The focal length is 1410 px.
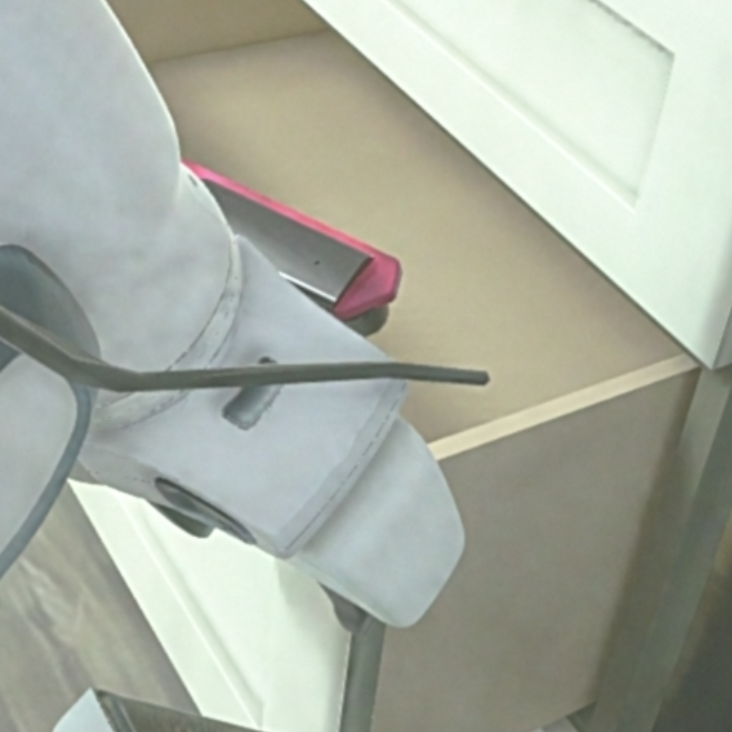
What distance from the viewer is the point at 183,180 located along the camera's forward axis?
37.4cm

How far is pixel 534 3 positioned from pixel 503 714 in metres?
0.38

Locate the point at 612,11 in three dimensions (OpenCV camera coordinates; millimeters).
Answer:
(106, -152, 599)

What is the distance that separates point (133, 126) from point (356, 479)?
0.12m

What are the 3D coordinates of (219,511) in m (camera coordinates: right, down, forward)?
(-0.040, 0.039, 0.384)

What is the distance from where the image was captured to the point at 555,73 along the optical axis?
645 mm

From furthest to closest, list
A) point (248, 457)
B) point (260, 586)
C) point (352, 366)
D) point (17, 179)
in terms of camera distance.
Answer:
point (260, 586) > point (248, 457) > point (352, 366) > point (17, 179)

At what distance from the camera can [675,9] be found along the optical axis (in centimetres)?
55.2

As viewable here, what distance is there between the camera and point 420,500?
0.42m

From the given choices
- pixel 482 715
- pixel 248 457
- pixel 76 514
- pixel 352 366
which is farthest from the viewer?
pixel 76 514

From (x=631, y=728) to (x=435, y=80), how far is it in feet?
1.23

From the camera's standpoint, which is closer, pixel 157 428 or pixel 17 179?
pixel 17 179

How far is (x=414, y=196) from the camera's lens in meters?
1.19

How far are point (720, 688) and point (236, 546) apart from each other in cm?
25.3

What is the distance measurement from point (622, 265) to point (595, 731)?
12.02 inches

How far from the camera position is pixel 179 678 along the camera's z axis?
129.2cm

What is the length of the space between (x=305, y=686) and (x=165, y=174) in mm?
347

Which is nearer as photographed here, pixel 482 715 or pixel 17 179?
pixel 17 179

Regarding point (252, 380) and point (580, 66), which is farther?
point (580, 66)

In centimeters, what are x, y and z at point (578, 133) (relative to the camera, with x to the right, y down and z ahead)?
(9.8, -10.7, 64.3)

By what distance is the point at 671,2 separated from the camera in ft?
1.82

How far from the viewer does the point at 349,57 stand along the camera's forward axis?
4.488 ft

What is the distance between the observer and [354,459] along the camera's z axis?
390mm
